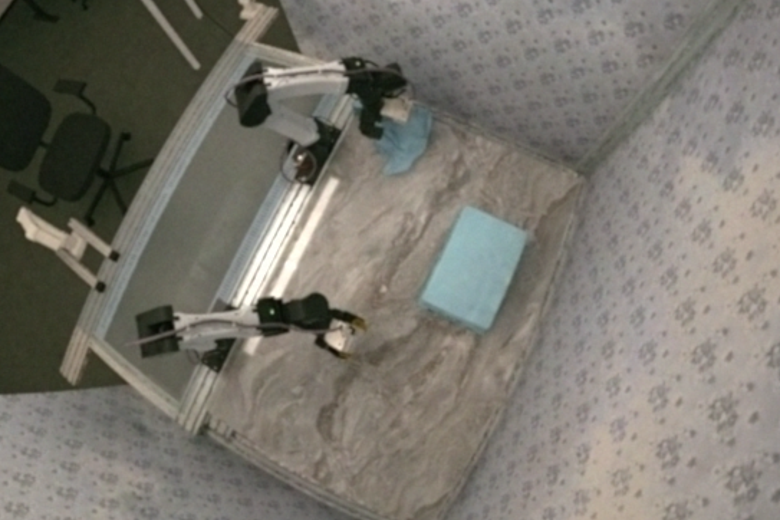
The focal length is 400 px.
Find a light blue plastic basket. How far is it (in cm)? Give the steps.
Location: (463, 277)
Opposite edges: (449, 321), (497, 218)
Size in the image = √((497 − 449)² + (321 − 218)²) = 114 px
Actual size ≈ 29.3 cm
Depth = focal length × actual size ÷ size in the image = 400 × 29.3 ÷ 114 = 102.8 cm
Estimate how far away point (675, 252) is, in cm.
47.7
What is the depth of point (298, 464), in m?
0.945
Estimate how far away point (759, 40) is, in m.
0.342
